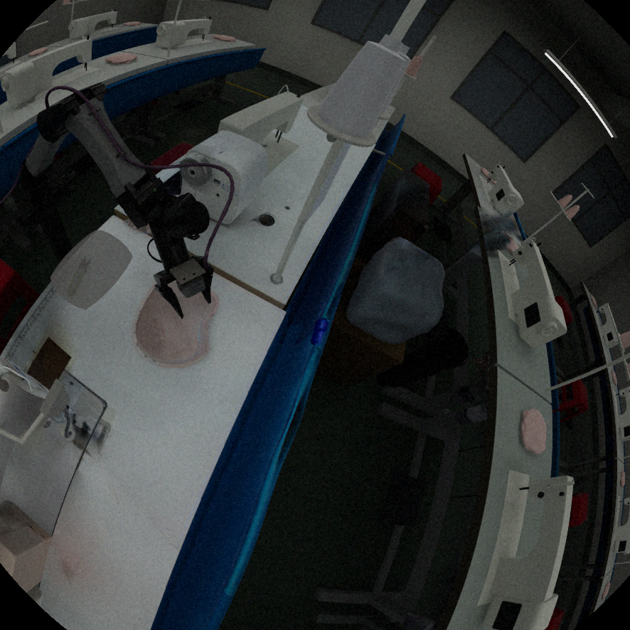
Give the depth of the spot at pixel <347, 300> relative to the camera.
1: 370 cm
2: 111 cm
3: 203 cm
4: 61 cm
2: 111 cm
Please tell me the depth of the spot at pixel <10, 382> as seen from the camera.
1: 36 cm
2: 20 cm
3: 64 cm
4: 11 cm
2: 20 cm
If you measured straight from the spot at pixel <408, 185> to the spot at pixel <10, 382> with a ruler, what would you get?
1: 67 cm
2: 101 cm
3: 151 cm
3: 151 cm
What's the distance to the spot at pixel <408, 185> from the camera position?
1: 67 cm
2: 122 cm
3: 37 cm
2: 122 cm
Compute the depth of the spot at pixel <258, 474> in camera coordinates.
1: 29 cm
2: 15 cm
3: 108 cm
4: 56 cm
4: 56 cm
